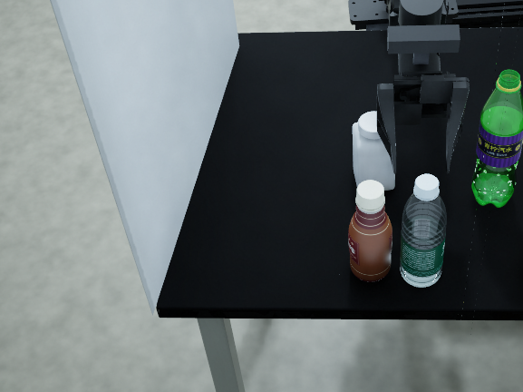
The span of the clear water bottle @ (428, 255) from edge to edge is 58 millimetres.
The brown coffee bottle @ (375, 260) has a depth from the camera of 1177 millimetres.
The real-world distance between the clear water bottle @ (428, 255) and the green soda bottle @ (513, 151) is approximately 194 millimetres.
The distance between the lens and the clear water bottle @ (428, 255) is 1150 millimetres.
